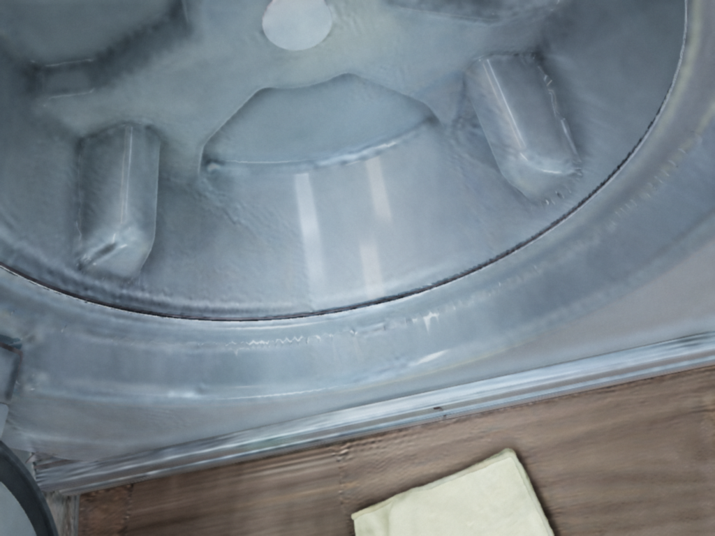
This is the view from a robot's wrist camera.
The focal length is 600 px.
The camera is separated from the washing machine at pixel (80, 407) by 10.1 in.
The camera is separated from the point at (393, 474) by 14.1 in.
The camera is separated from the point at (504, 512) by 13.1 in.
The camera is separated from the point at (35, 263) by 8.8 in.
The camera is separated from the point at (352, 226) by 12.4 in.
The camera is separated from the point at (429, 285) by 11.5 in.
